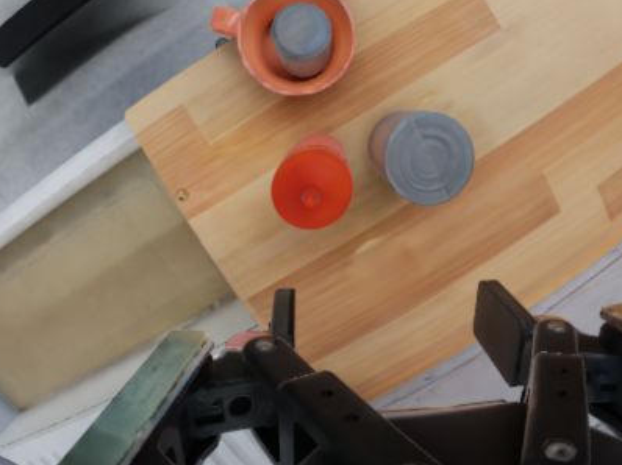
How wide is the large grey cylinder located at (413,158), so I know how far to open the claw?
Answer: 4.3 cm or so.
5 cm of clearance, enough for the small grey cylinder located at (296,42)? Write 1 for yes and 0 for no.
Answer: 1
